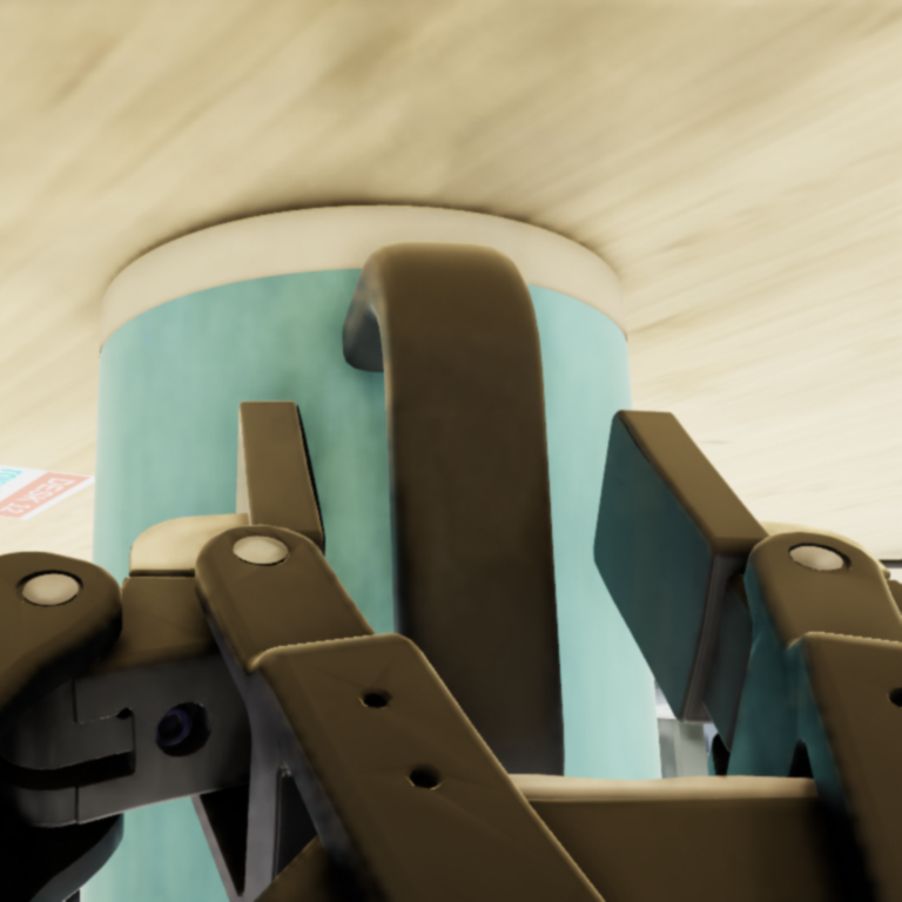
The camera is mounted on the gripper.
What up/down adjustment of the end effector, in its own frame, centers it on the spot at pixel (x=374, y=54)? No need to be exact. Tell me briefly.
Should be 5 centimeters up.
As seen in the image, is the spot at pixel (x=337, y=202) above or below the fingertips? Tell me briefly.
The spot at pixel (x=337, y=202) appears above the fingertips in the image.
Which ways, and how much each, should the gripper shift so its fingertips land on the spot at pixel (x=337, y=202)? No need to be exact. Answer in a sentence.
Travel 1 centimeter to the left, 2 centimeters up and 4 centimeters forward.
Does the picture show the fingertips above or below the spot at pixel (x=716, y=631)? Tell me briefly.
In the picture, the fingertips are above the spot at pixel (x=716, y=631).
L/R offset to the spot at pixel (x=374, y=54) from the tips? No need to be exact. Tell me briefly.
1 centimeter to the left, more or less.
